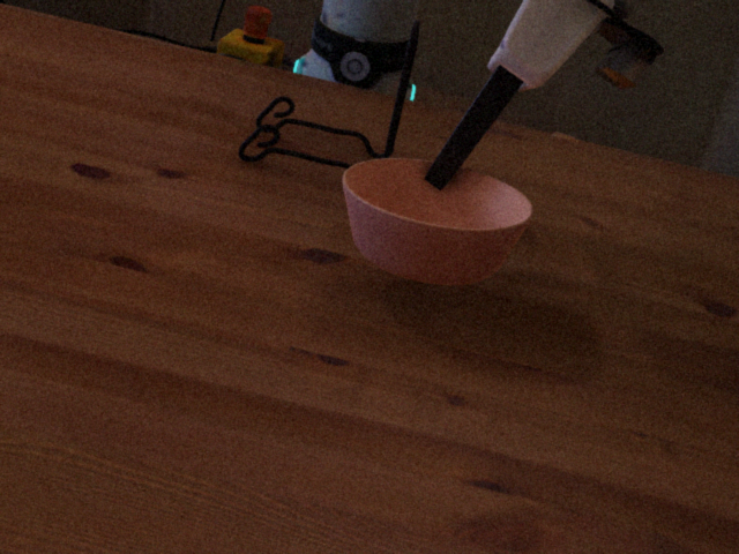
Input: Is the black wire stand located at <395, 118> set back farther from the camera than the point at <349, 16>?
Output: no
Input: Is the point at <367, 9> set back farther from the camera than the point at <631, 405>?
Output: yes
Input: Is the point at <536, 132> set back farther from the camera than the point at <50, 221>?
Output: yes
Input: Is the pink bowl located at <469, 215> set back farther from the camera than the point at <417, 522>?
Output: yes
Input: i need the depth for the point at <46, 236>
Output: about 795 mm
